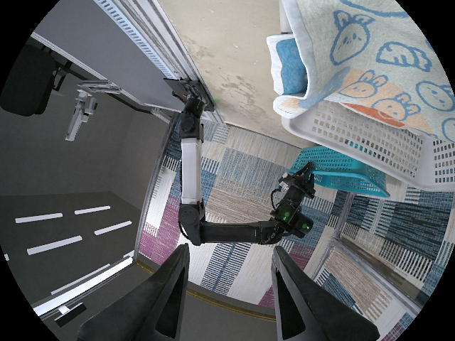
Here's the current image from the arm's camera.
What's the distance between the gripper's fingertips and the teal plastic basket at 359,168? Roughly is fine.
~39 cm
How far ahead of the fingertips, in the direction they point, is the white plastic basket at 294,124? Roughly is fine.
~19 cm
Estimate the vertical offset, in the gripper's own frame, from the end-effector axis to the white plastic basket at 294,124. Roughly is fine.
up: 5 cm
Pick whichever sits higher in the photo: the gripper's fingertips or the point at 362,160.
the point at 362,160
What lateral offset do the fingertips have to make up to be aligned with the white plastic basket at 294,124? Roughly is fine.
right: 10 cm
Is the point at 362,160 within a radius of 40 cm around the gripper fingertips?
yes
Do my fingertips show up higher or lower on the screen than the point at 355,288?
higher
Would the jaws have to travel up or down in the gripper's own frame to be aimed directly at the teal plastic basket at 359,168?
down
